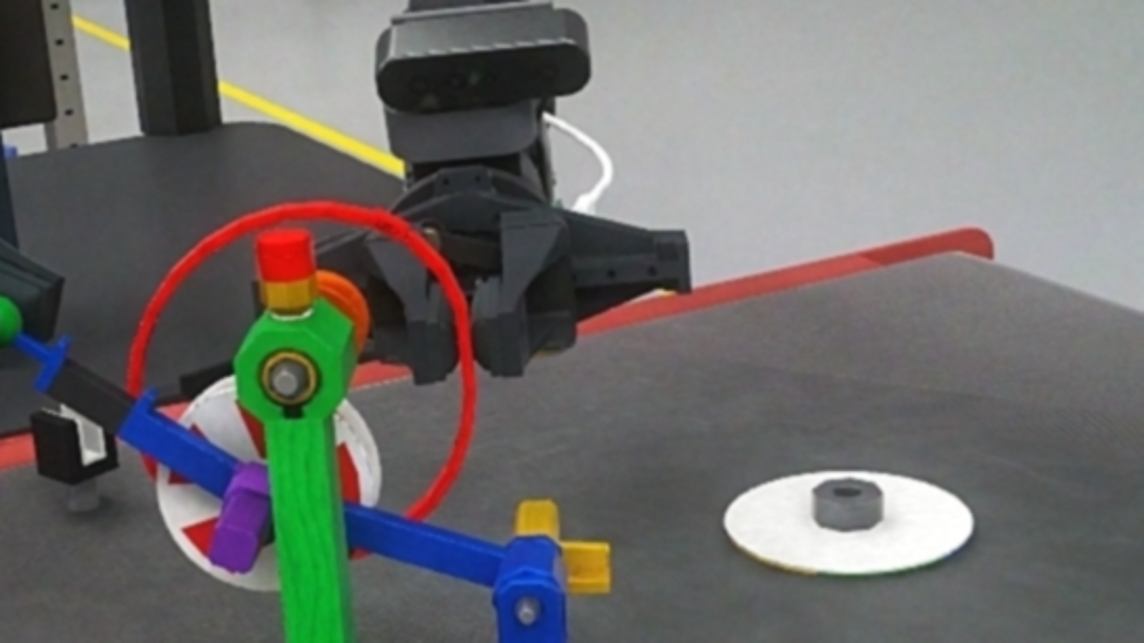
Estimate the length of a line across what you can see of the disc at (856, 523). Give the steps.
Real size ≈ 10.3 cm
Edge pixels: (724, 523), (971, 523)
Apparent size = 971 − 724 = 247 px
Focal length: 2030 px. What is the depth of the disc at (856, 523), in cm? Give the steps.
Depth = focal length × real size / apparent size = 2030 × 10.3 / 247 = 84.7 cm
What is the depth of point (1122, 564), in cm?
81.3
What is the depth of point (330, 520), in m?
0.614
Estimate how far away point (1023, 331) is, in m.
1.081
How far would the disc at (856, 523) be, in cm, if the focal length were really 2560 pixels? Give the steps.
Depth = focal length × real size / apparent size = 2560 × 10.3 / 247 = 106.8 cm
